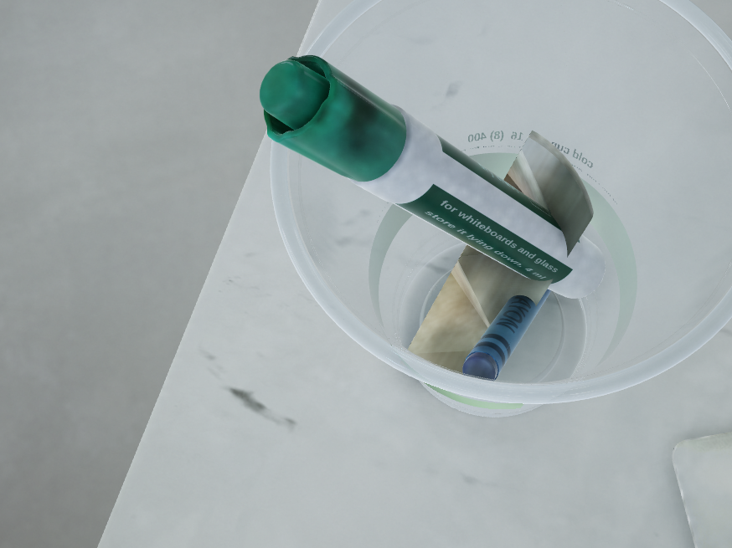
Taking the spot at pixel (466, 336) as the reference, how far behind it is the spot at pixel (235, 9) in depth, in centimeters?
That's about 31.7 cm.

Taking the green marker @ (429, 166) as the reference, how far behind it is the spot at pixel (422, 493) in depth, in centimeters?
That's about 7.7 cm.

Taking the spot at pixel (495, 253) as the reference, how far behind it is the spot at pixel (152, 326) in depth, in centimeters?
That's about 29.3 cm.

